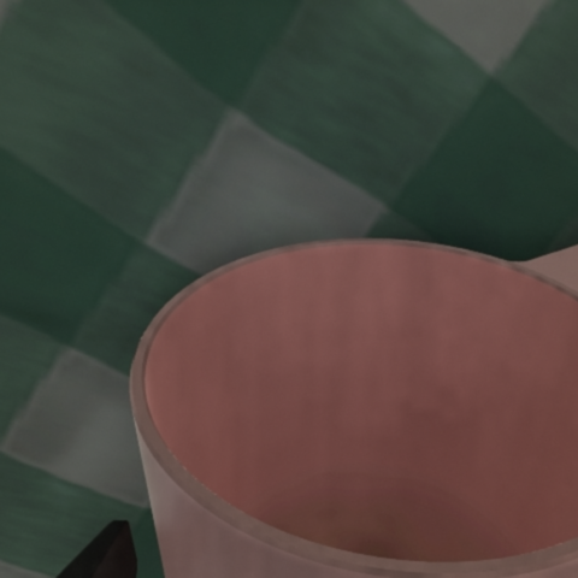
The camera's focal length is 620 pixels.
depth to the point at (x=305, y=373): 5.3 inches
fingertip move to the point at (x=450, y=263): right: 0.7 inches, up: 1.8 inches and forward: 1.0 inches
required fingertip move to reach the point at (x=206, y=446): left: 1.2 inches, up: 0.7 inches and forward: 0.2 inches
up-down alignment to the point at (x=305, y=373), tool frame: up: 0.8 inches
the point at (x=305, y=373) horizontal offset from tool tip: left: 0.4 inches
